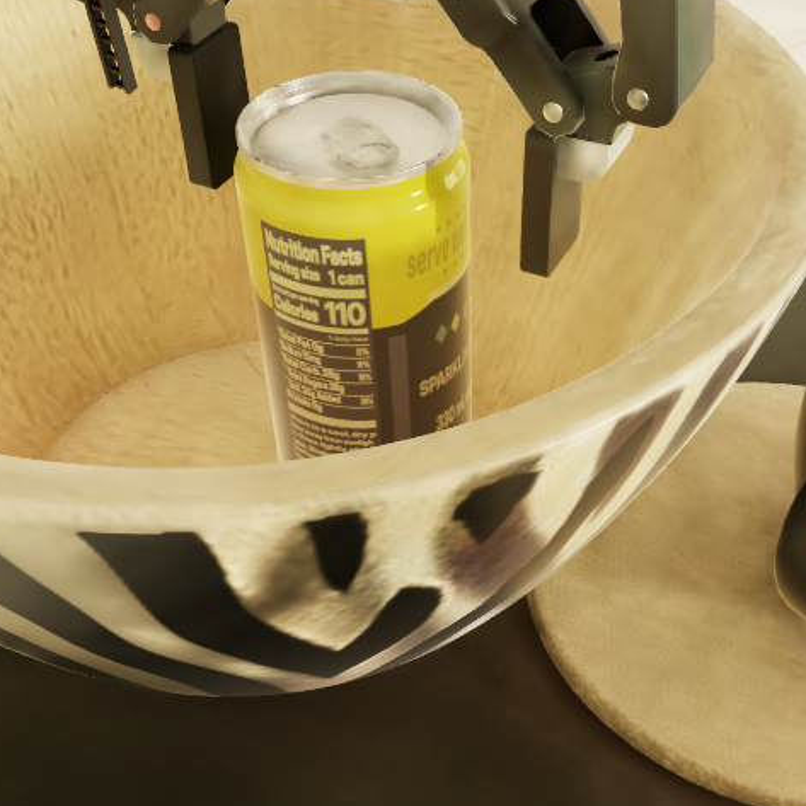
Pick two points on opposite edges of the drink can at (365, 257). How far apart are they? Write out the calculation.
Physical span: about 5.5 cm
Endpoints: (250, 275), (470, 241)
Span in pixels = sqrt((470 - 250)^2 + (275 - 241)^2) = 223 px
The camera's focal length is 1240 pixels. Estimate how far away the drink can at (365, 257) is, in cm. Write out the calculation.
Depth = focal length * physical span / span in pixels = 1240 * 5.5 / 223 = 30.6 cm
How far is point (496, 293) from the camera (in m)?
0.443
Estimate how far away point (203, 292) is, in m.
0.464
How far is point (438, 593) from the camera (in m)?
0.258
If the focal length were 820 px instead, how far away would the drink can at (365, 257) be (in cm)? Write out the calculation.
Depth = focal length * physical span / span in pixels = 820 * 5.5 / 223 = 20.2 cm
